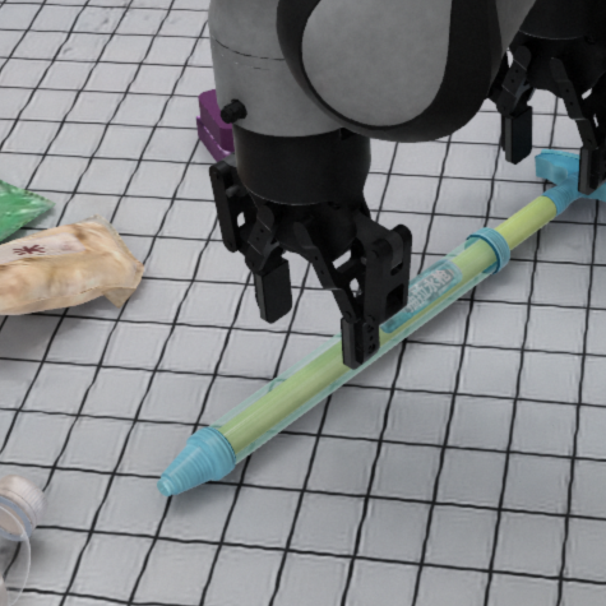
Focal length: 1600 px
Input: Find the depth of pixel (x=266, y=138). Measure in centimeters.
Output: 84.5 centimetres
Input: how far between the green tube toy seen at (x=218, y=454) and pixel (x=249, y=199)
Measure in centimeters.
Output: 15.4 centimetres
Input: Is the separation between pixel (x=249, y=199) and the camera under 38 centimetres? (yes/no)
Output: no
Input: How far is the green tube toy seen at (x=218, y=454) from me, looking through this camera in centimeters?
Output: 92.3 centimetres
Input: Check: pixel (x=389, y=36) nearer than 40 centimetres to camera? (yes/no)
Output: no
